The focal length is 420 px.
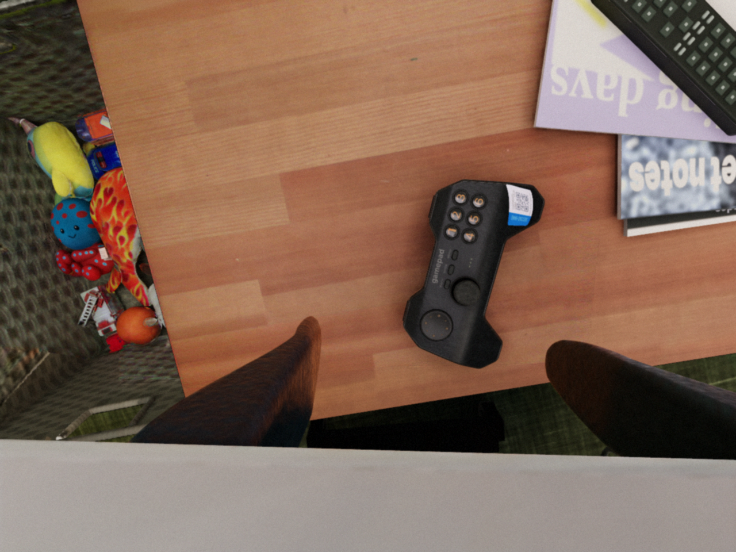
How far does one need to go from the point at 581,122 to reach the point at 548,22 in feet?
0.279

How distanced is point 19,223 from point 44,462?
0.871 m

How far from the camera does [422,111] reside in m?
0.354

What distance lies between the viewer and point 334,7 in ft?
1.116

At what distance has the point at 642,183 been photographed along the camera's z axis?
1.149 feet

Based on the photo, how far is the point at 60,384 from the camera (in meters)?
0.730

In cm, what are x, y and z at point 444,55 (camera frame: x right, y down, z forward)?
(6.2, -18.0, 34.6)

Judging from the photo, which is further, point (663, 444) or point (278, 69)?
point (278, 69)

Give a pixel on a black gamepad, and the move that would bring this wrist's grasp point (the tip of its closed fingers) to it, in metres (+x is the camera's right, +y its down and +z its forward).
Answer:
(478, 240), offset (0.062, -0.052, 0.169)

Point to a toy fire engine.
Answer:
(95,301)

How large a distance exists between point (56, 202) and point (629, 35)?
0.900m

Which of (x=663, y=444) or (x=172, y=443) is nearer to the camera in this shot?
(x=172, y=443)

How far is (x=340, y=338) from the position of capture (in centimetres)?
39.1

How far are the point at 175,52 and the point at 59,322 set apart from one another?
633 millimetres

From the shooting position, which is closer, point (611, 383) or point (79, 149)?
point (611, 383)

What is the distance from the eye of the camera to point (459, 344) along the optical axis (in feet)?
1.126

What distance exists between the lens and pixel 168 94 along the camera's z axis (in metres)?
0.354

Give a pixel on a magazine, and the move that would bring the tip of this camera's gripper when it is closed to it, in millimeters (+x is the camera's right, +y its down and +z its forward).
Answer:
[571, 85], offset (136, -175, 173)

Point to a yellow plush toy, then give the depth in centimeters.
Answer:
(56, 153), 72.5 centimeters

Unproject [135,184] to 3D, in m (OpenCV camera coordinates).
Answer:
(-0.202, -0.079, 0.368)

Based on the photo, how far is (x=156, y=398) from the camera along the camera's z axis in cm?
58.9
